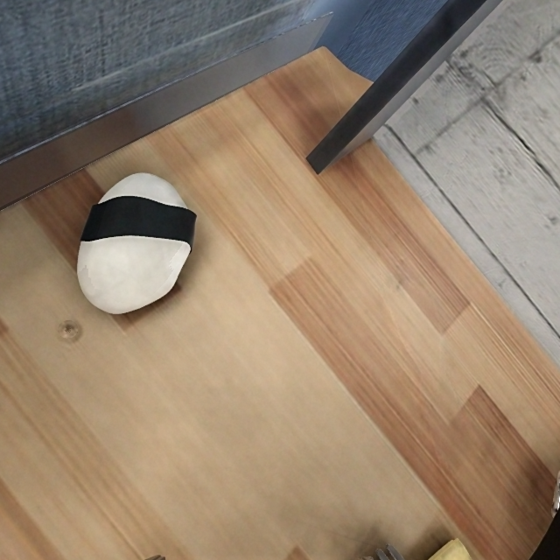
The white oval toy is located 4.4 inches from the end effector's fingertips.
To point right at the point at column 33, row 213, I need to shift 3.6 inches left and 3.5 inches up.
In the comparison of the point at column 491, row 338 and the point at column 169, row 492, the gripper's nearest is the point at column 169, row 492.
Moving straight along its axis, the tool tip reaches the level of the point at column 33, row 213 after 3.3 inches.
